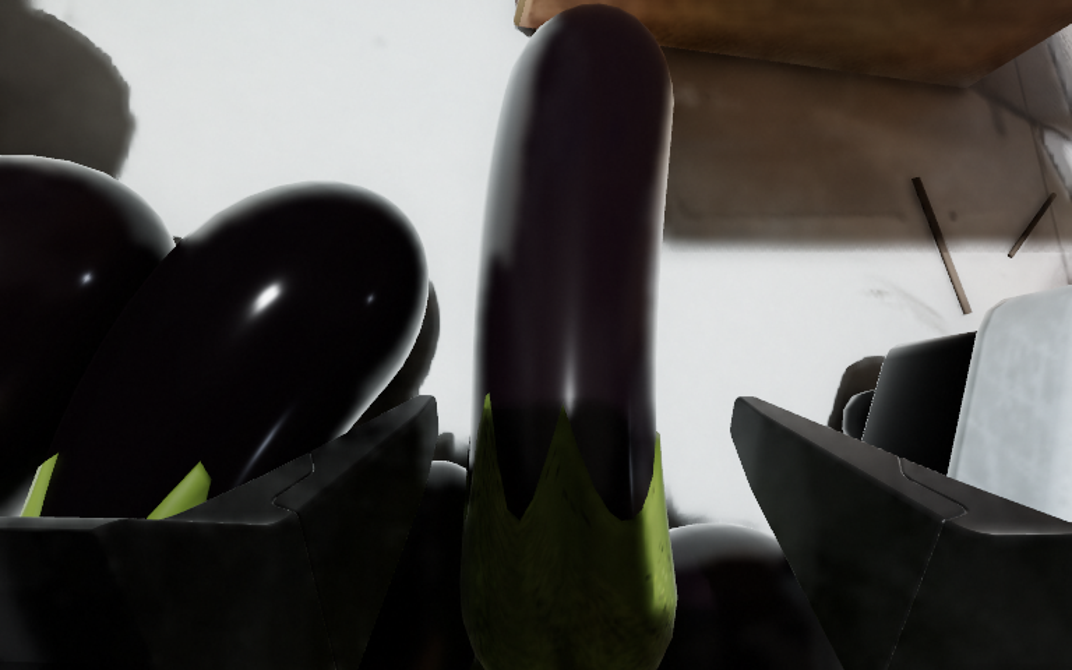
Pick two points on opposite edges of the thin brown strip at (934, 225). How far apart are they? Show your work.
Actual span: about 7.9 cm
Edge pixels: (915, 177), (968, 313)
Span in the image = sqrt((968 - 915)^2 + (313 - 177)^2) = 146 px
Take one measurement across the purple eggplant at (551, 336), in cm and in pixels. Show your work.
Actual span: about 4.9 cm
Edge pixels: (473, 336), (657, 336)
Span in the image = 657 - 473 = 184 px
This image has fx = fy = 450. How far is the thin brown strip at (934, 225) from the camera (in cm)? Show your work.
Distance = focal length * actual span / span in the image = 450 * 7.9 / 146 = 24.3 cm
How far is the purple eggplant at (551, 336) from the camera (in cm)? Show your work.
Distance = focal length * actual span / span in the image = 450 * 4.9 / 184 = 12.0 cm
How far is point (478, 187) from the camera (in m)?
0.181
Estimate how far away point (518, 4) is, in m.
0.191
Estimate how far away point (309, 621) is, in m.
0.061
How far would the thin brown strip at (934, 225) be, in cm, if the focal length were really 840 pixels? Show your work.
Distance = focal length * actual span / span in the image = 840 * 7.9 / 146 = 45.5 cm
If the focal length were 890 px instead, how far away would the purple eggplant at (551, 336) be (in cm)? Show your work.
Distance = focal length * actual span / span in the image = 890 * 4.9 / 184 = 23.7 cm
